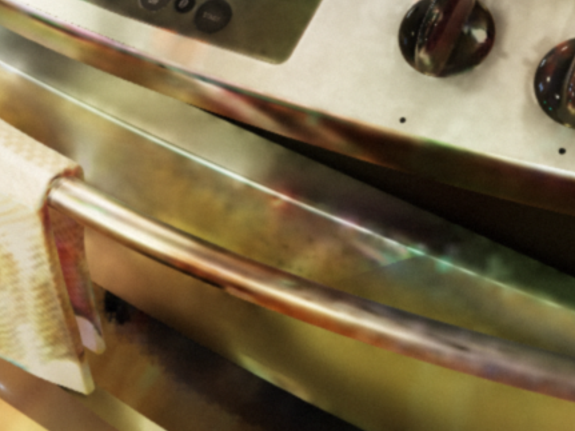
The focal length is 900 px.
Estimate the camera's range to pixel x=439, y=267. 576 millimetres.
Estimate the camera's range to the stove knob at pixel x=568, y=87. 425 millimetres.
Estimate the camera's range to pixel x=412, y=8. 480 millimetres.
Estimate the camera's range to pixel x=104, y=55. 539 millimetres.
